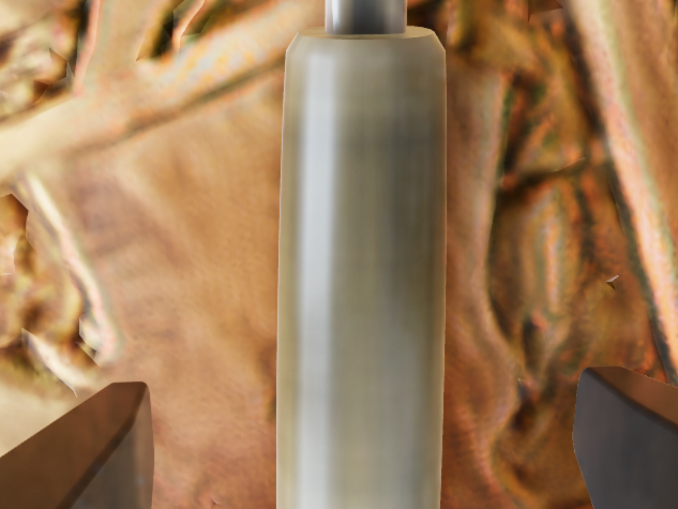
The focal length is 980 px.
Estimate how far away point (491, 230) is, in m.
0.124
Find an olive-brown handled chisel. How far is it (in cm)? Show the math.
Position in the image: (386, 503)
Opposite edges: (277, 303), (445, 305)
Size in pixels = √((445 − 277)² + (305 − 303)²) = 168 px
True size ≈ 1.9 cm
Depth = focal length × true size / size in pixels = 980 × 1.9 / 168 = 11.1 cm
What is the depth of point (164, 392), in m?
0.129
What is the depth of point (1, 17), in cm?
11.0
